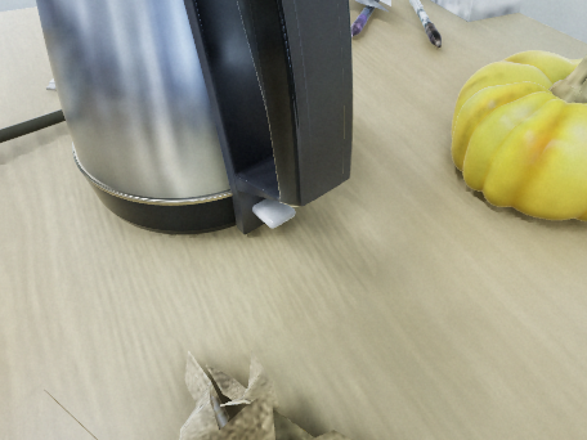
> The pen at (417, 7) is how far from the camera?
0.47m
> The yellow pumpkin at (510, 120) — depth?
0.22m
> Of the point at (137, 53) and the black power cable at (35, 122), which has the smaller depth?
the point at (137, 53)
> So how far is the black power cable at (35, 122) from the pen at (417, 7)?
0.41m
> distance from camera to the point at (40, 328)?
0.20m
> how far away is the point at (579, 128) from the camera in this shot
0.21m
> Does the camera see the point at (577, 143) at a greater distance than the point at (353, 9)? Reply YES or NO.
NO
